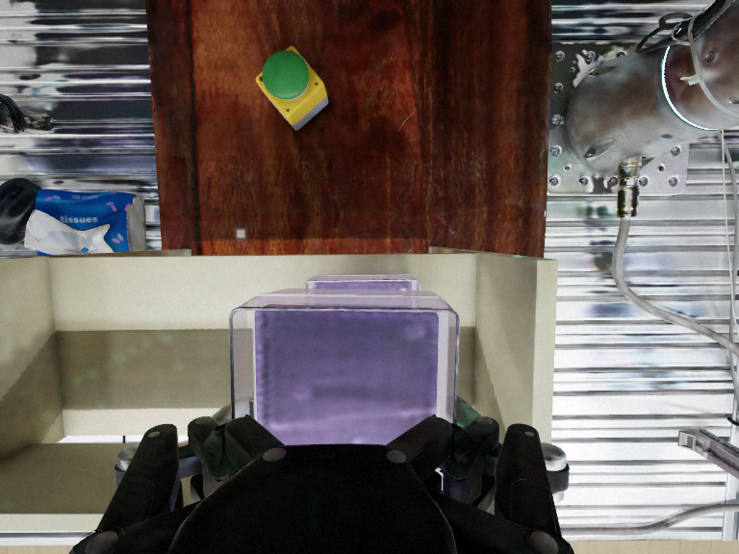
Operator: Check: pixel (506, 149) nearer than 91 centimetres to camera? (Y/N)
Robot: Y
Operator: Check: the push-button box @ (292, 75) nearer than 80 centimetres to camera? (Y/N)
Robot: Y
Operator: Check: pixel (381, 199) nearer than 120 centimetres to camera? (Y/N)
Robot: Y
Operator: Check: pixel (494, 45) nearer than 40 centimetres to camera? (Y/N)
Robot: N
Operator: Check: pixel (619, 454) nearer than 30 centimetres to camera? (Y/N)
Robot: N
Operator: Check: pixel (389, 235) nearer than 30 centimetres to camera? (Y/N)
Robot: N
